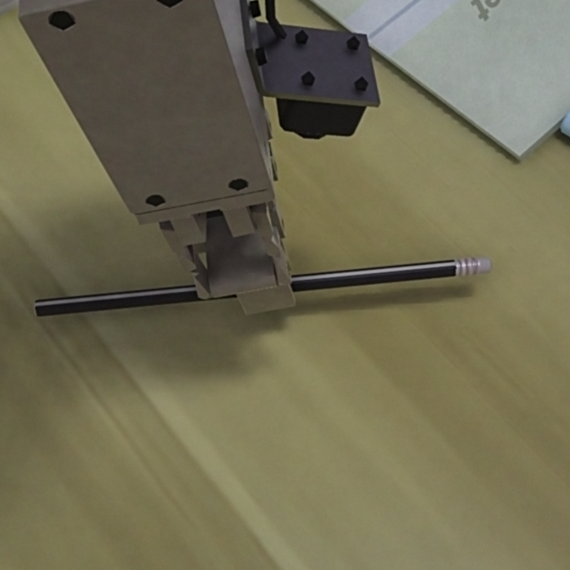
In terms of depth, which comes first from the camera: the spot at pixel (289, 205) or the spot at pixel (433, 532)? -> the spot at pixel (433, 532)
Could you figure out which of the spot at pixel (261, 29) and the black pencil at pixel (308, 281) is farther away? -> the black pencil at pixel (308, 281)
the camera and the spot at pixel (300, 466) more than 20 centimeters apart? -> yes
Relative to the camera, is the spot at pixel (178, 173) farther off than the spot at pixel (163, 268)? -> no
How far into the scene is the spot at pixel (162, 408), counting from the camera? Round it. -> ~38 centimeters
Estimate the distance that separates the black pencil at pixel (308, 281) and the spot at pixel (162, 408). Round it. -> ~8 centimeters
How far do you reckon the spot at pixel (300, 466) is from the spot at pixel (261, 29)? Round it. -> ~18 centimeters
